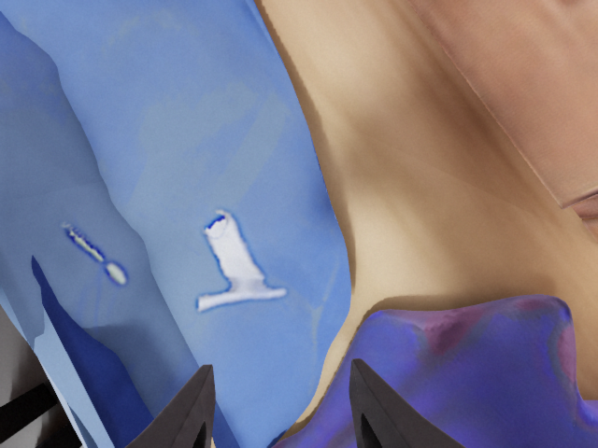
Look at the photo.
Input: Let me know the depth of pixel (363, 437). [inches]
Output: Estimated at 3.7 in.
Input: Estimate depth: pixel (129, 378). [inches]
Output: Approximately 8.5 in.
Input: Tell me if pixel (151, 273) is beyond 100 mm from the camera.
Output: yep
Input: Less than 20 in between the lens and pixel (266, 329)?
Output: yep
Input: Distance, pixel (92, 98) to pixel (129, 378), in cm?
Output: My estimate is 17.5 cm.
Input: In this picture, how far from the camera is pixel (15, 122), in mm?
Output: It's about 189 mm away.
